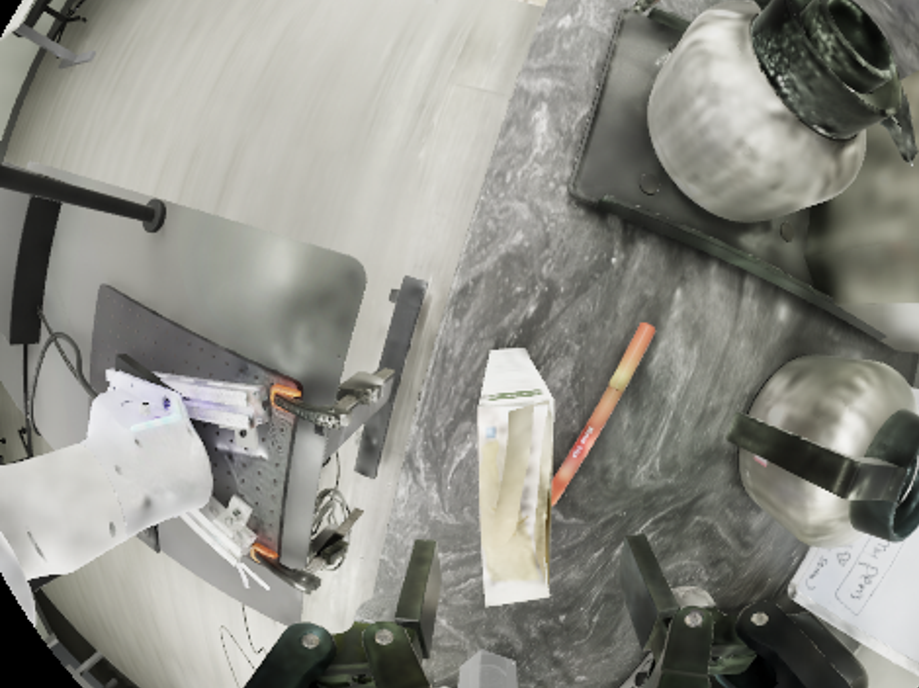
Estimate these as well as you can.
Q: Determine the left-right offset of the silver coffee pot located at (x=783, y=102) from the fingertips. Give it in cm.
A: right: 15 cm
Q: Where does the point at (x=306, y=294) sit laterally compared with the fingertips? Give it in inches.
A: left: 9 in
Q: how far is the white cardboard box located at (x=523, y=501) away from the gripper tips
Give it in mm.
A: 19 mm
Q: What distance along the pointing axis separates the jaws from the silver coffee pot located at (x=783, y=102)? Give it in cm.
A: 7 cm
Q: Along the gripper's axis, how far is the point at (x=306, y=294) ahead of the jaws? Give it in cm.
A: 31 cm
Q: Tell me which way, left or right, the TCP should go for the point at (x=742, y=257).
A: right
